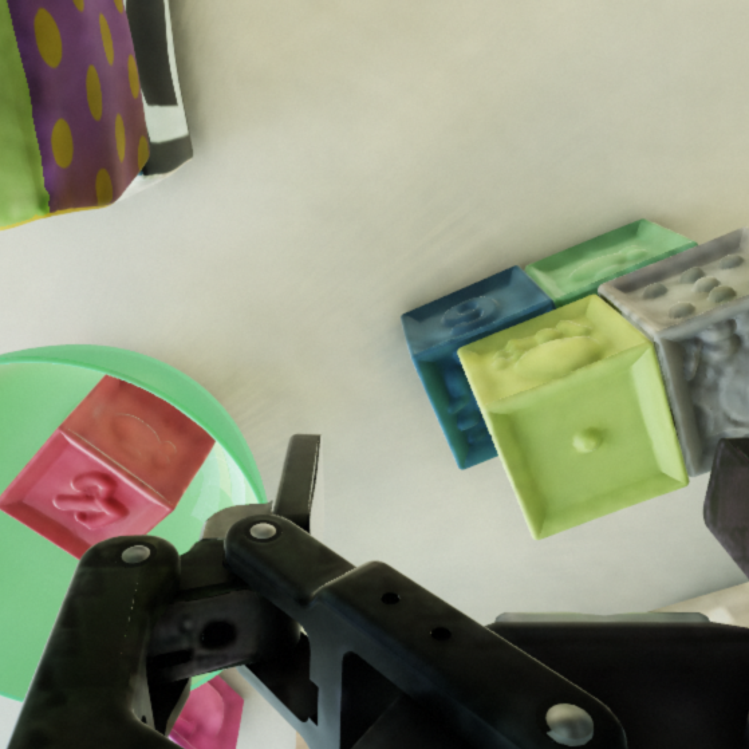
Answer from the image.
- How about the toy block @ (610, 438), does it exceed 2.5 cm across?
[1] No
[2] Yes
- 2
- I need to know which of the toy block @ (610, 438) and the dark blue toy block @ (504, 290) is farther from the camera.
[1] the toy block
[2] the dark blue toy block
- 2
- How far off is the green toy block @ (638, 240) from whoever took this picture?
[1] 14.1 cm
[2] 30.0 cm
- 2
